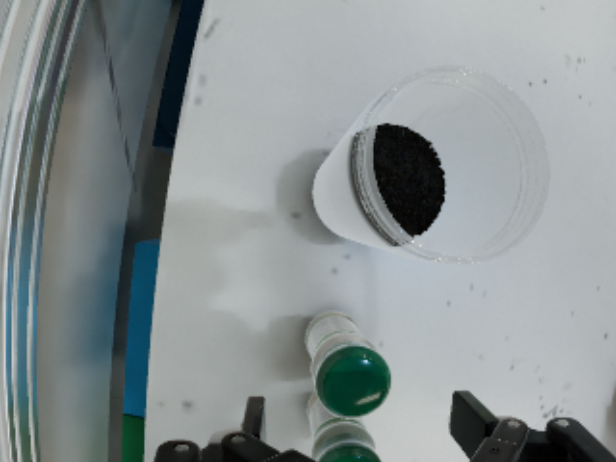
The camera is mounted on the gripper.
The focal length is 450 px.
Judging by eye, the clear jar at (484, 147) is 17.3 cm from the camera.
Relative to the camera, point (208, 64) sits at a depth of 29.8 cm.
Relative to the camera, point (243, 401) sits at a depth of 30.6 cm.
Of point (584, 170) and point (89, 183), the camera is closer to point (584, 170).
From the camera's viewpoint, the closer of point (114, 93) and point (595, 241) is point (595, 241).
Going straight from point (208, 64) to the clear jar at (484, 147) covers 20.5 cm.
The camera depth at point (16, 399) is 32.0 cm.
